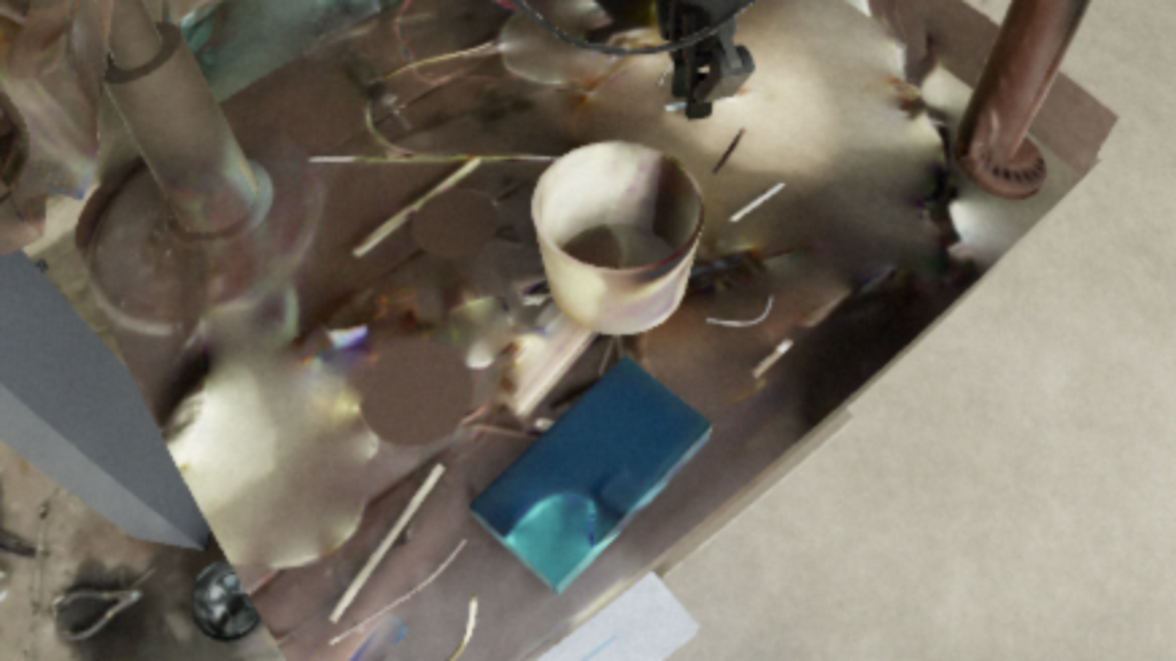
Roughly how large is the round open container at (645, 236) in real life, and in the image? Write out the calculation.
True span: about 12.9 cm
Edge pixels: (617, 140), (617, 333)
Span in pixels = 333 - 140 = 193 px
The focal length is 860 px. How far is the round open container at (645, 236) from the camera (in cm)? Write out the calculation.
Distance from the camera = focal length * true span / span in pixels = 860 * 12.9 / 193 = 57.5 cm
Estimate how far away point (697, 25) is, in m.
0.57
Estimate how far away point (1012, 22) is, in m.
0.50
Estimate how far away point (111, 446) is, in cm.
100.2
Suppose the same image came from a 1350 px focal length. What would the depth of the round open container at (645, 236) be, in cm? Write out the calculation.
Distance from the camera = focal length * true span / span in pixels = 1350 * 12.9 / 193 = 90.2 cm
